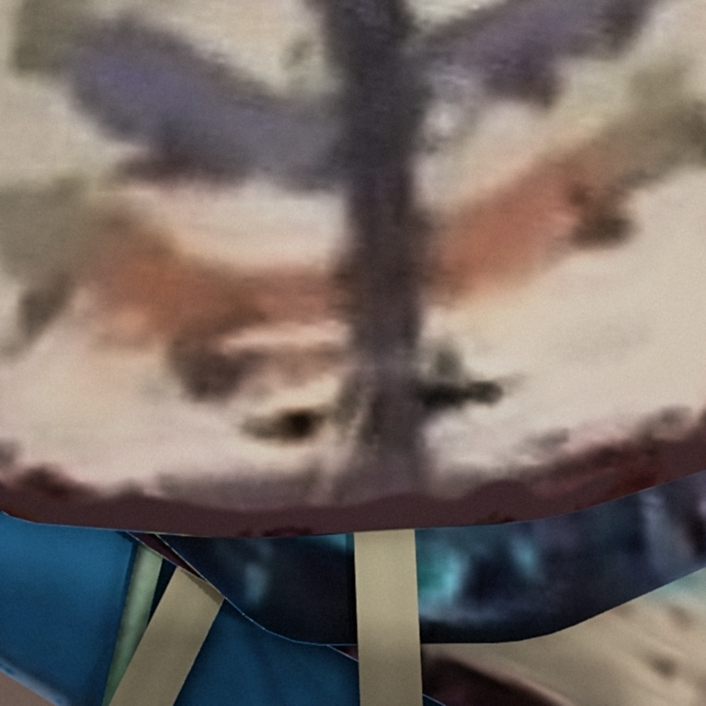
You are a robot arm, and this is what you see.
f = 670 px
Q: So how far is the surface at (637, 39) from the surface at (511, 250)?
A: about 1.5 inches
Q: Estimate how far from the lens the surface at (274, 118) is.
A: about 3.8 inches
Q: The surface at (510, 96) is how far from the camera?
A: about 3.9 inches
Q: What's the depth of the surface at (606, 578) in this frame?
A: about 3.7 inches
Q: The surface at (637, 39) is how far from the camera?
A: about 3.9 inches
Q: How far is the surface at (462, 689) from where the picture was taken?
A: about 3.8 inches
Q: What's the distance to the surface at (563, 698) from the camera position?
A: about 3.8 inches
